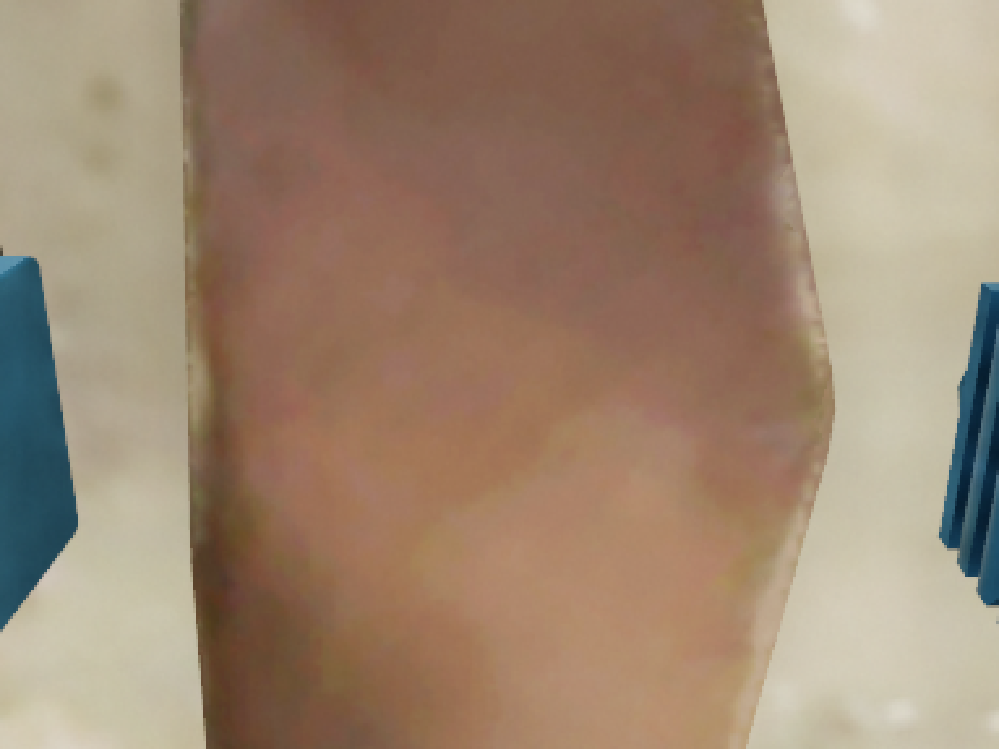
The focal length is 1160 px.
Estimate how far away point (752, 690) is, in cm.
9.8
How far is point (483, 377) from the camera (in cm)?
9.4
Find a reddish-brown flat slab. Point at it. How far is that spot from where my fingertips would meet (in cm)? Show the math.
Where the fingertips would meet: pixel (513, 402), depth ~ 8.5 cm
Reddish-brown flat slab: pixel (400, 129), depth ~ 9.2 cm
Ahead = object depth - fingertip depth = 9.2 - 8.5 = 0.7 cm
Right of the fingertips ~ -0.9 cm
Down from the fingertips ~ -2.2 cm
Distance = sqrt(ahead**2 + right**2 + down**2) = sqrt(0.7**2 + (-0.9)**2 + (-2.2)**2) = 2.5 cm
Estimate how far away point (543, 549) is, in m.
0.096
